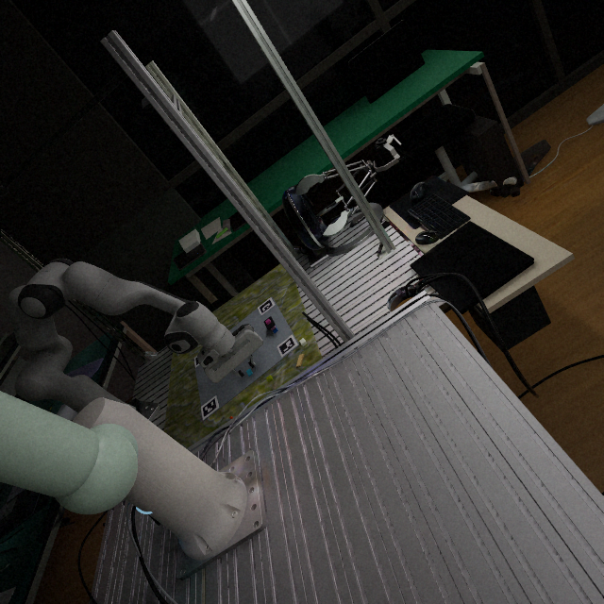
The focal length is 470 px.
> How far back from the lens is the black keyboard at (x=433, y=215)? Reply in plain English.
The black keyboard at (x=433, y=215) lies at roughly 150.6 centimetres from the camera.
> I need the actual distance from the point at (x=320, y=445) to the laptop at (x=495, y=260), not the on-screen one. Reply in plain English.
The actual distance between the point at (x=320, y=445) and the laptop at (x=495, y=260) is close to 62.9 centimetres.
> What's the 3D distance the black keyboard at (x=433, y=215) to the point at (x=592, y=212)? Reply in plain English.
The Euclidean distance from the black keyboard at (x=433, y=215) to the point at (x=592, y=212) measures 118.3 centimetres.
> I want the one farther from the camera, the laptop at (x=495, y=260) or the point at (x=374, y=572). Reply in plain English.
Between the laptop at (x=495, y=260) and the point at (x=374, y=572), the one lying at greater depth is the laptop at (x=495, y=260).
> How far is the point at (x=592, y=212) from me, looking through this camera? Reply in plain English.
Along the camera's viewing axis, the point at (x=592, y=212) is 221.4 centimetres out.
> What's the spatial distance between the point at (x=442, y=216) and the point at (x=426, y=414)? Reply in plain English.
The point at (x=442, y=216) and the point at (x=426, y=414) are 76.7 centimetres apart.
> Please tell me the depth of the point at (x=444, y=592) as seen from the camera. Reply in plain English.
The point at (x=444, y=592) appears at a camera distance of 68.7 centimetres.
